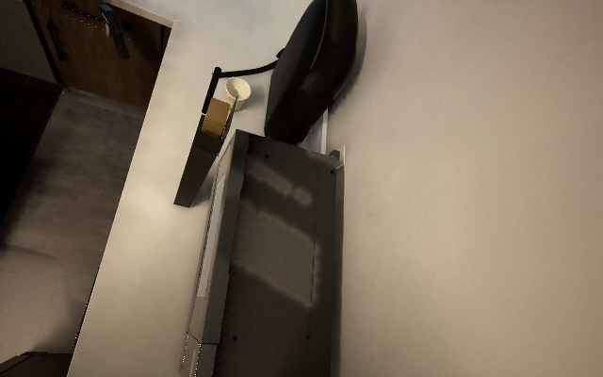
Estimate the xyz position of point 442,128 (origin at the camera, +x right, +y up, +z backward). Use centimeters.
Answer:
(30.0, 12.7, -65.7)

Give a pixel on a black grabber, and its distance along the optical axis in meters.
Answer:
(108, 16), 1.002 meters

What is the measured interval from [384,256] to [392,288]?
0.250ft

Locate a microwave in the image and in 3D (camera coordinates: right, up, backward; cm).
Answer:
(261, 247), at (-9.5, -14.0, -73.4)

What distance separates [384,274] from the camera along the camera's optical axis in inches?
28.28

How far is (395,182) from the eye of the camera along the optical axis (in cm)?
75.7

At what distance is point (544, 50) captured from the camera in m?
0.498

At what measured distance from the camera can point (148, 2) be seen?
113.2cm

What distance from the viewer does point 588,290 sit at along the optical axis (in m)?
0.382

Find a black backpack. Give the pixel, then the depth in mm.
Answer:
(333,26), 874 mm

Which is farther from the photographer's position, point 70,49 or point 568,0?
point 70,49

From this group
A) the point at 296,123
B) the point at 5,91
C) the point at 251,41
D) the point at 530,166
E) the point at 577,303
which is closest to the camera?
the point at 577,303

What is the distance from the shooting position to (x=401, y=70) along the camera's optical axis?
83.5 centimetres

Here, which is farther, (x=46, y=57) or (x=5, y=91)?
(x=5, y=91)

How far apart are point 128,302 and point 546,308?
0.916 meters

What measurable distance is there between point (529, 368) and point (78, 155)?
1986 mm

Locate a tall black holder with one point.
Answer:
(192,182)

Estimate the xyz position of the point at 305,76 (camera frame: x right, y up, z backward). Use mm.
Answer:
(13, 337, -933)

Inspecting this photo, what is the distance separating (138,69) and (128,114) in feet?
1.628

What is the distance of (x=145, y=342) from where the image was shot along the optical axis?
0.828m

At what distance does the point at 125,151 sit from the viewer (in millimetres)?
1762
